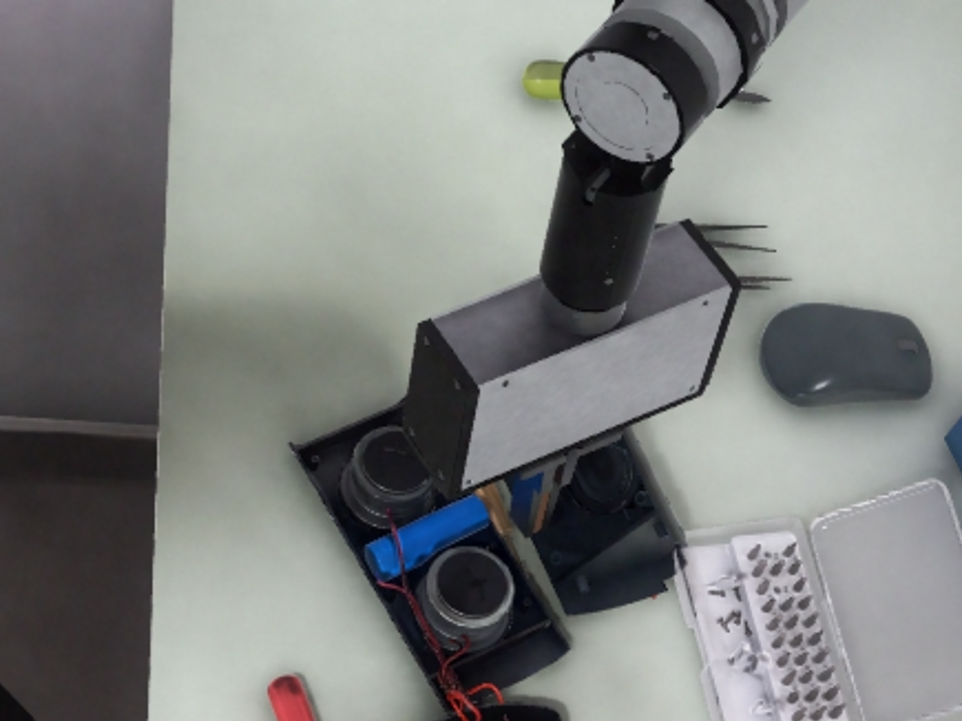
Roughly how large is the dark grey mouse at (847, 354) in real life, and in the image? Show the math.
Real size ≈ 9.5 cm
Opposite edges: (759, 354), (931, 354)
Apparent size = 931 - 759 = 172 px
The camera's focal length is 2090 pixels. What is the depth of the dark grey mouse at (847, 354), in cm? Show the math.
Distance = focal length * real size / apparent size = 2090 * 9.5 / 172 = 115.4 cm
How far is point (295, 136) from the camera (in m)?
1.206
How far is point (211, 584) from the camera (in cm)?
106.2
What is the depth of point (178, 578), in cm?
106.2
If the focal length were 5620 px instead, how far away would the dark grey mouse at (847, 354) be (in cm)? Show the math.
Distance = focal length * real size / apparent size = 5620 * 9.5 / 172 = 310.4 cm
